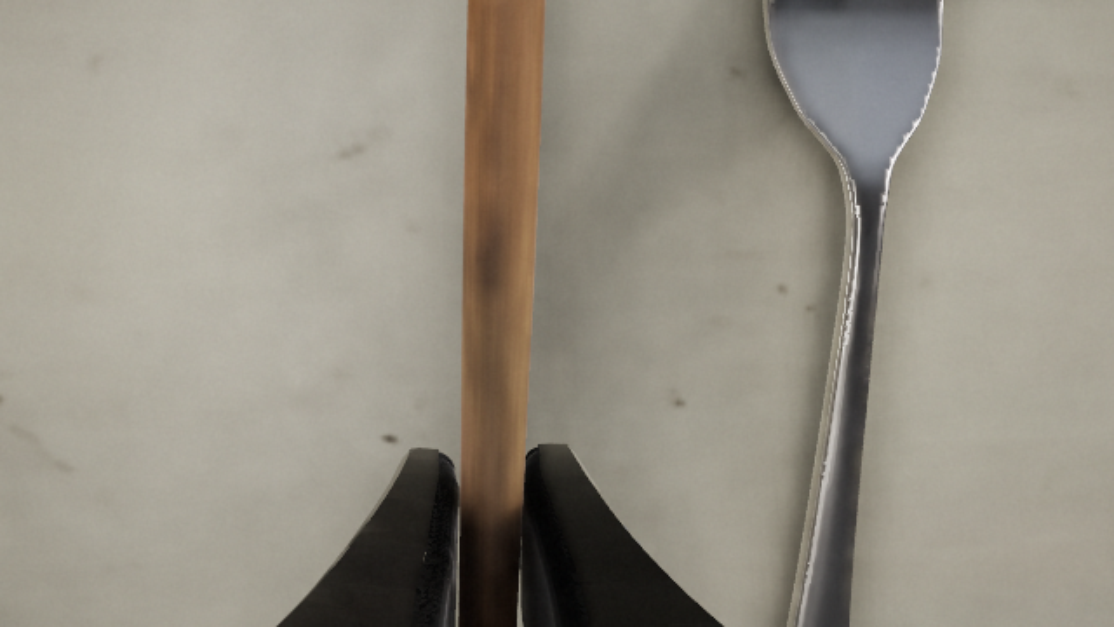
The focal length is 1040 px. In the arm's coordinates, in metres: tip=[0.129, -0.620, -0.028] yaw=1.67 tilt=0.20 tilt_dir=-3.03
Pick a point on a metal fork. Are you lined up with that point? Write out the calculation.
Metal fork: at (860, 80)
Spot straight below the gripper: (485, 438)
Gap right in the image ~ 0.048 m
Gap up in the image ~ 0.050 m
Image right, in the arm's axes = (cos(yaw), sin(yaw)) = (cos(1.67), sin(1.67)) = (-0.099, 0.995)
Image up, in the arm's axes = (-sin(yaw), cos(yaw)) = (-0.995, -0.099)
Move = gap right * image right + gap up * image up = 0.048 * (-0.099, 0.995) + 0.050 * (-0.995, -0.099) = (-0.055, 0.043) m
Target = tip + move = (0.129, -0.620) + (-0.055, 0.043) = (0.074, -0.577) m
Distance to move = sqrt((-0.055)**2 + 0.043**2) = 0.070 m
Lined up (within 0.02 m)? 0.070 >= 0.02, so no
